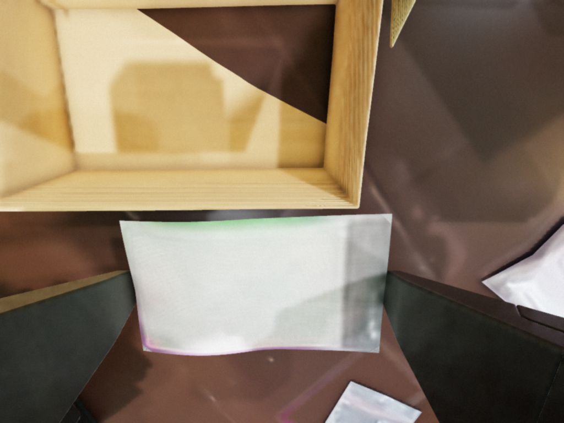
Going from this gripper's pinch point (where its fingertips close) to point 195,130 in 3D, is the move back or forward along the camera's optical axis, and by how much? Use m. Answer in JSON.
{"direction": "forward", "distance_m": 0.046}

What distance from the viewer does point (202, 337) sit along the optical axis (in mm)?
93

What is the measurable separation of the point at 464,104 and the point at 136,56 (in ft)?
0.466

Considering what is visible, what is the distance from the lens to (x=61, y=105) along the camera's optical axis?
0.135 meters

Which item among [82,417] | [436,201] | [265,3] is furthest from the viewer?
[82,417]

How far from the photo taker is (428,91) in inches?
5.29

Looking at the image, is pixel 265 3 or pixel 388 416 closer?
pixel 265 3

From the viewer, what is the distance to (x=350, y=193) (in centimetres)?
10.8

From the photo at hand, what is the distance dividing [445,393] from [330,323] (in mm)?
37

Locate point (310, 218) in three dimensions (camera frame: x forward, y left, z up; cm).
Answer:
(8.4, -0.8, -0.2)

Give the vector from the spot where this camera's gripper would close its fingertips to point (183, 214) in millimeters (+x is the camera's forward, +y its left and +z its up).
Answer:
(60, 42, 20)

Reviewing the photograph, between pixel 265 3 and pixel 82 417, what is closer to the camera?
pixel 265 3

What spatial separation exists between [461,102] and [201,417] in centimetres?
22.4

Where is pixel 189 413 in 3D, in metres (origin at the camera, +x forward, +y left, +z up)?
(0.192, 0.057, -0.125)

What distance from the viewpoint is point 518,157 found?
14.2cm

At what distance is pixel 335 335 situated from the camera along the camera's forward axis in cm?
9.7

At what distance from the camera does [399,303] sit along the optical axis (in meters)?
0.081

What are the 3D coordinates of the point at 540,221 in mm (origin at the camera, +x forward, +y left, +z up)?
(151, -125, -5)

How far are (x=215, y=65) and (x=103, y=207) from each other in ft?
0.244

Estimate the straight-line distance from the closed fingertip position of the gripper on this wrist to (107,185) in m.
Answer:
0.076

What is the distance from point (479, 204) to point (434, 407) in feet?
0.367

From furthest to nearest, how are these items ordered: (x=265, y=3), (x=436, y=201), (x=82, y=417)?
(x=82, y=417) > (x=436, y=201) > (x=265, y=3)

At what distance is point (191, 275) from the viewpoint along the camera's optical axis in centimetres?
8.5

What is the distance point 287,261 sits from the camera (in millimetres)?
86

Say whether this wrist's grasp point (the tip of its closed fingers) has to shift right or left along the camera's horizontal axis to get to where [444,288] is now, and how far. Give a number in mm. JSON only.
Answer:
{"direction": "right", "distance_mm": 42}

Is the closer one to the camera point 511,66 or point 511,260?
point 511,66

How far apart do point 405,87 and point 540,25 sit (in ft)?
0.185
